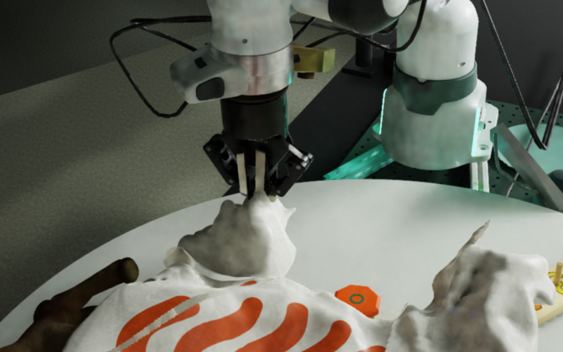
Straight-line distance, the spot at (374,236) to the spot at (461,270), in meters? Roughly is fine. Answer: 0.23 metres
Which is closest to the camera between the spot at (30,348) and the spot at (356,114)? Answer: The spot at (30,348)
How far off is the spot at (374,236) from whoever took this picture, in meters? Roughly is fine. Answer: 1.08 metres
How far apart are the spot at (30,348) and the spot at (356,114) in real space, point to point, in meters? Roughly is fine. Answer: 0.83 metres
